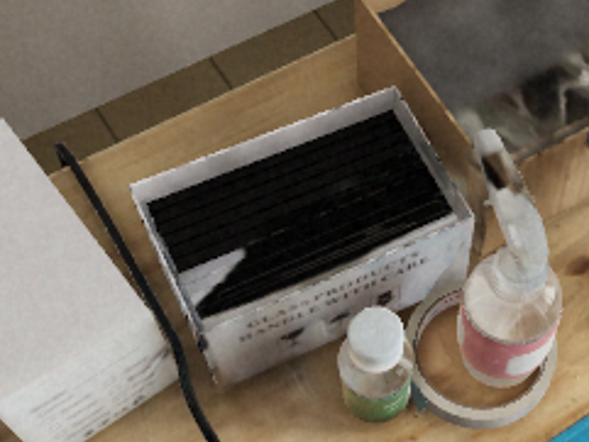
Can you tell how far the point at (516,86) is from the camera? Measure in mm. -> approximately 695 millimetres
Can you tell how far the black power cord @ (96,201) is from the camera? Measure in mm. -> approximately 749 millimetres
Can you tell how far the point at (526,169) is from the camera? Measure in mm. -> approximately 642 millimetres
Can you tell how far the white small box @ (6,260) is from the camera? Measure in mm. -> approximately 635 millimetres
